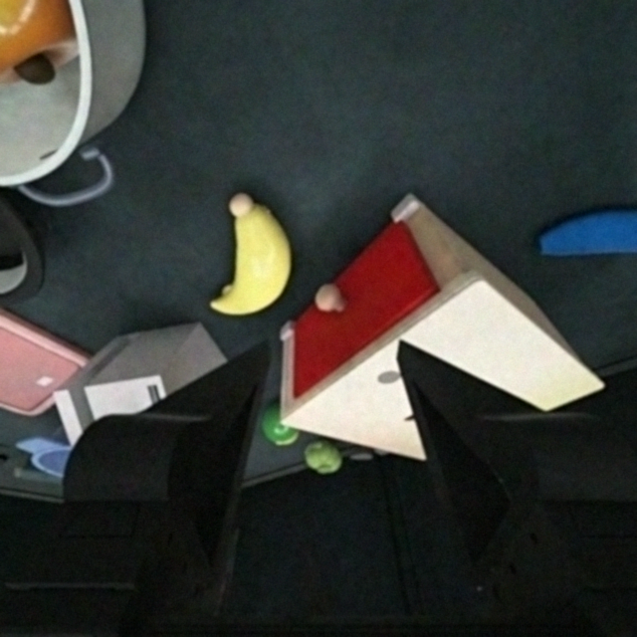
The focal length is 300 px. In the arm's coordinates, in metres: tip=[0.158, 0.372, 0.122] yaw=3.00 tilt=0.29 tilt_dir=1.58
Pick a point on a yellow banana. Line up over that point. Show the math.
Yellow banana: at (260, 234)
Going straight down, the gripper lands at: (321, 228)
Gap right in the image ≈ -0.035 m
Gap up in the image ≈ 0.010 m (measured in the arm's xy plane; from this camera angle, the point appears below the landing spot)
Image right, in the arm's axes = (cos(yaw), sin(yaw)) = (cos(3.00), sin(3.00)) = (-0.990, 0.141)
Image up, in the arm's axes = (-sin(yaw), cos(yaw)) = (-0.141, -0.990)
Move = gap right · image right + gap up · image up = -0.035 · (-0.990, 0.141) + 0.010 · (-0.141, -0.990) = (0.033, -0.015) m
Goal = tip + move = (0.158, 0.372) + (0.033, -0.015) = (0.191, 0.357) m
Length of the move = √(0.033² + (-0.015)²) = 0.036 m
Lined up before moving (within 0.02 m)? 0.036 ≥ 0.02, so no
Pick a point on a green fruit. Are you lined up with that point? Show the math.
Green fruit: at (321, 457)
Going straight down, the gripper lands at: (321, 228)
Gap right in the image ≈ 0.002 m
Gap up in the image ≈ -0.331 m
Image right, in the arm's axes = (cos(yaw), sin(yaw)) = (cos(3.00), sin(3.00)) = (-0.990, 0.141)
Image up, in the arm's axes = (-sin(yaw), cos(yaw)) = (-0.141, -0.990)
Move = gap right · image right + gap up · image up = 0.002 · (-0.990, 0.141) + (-0.331) · (-0.141, -0.990) = (0.045, 0.328) m
Goal = tip + move = (0.158, 0.372) + (0.045, 0.328) = (0.203, 0.700) m
Length of the move = √(0.045² + 0.328²) = 0.331 m
Lined up (within 0.02 m)? 0.331 ≥ 0.02, so no
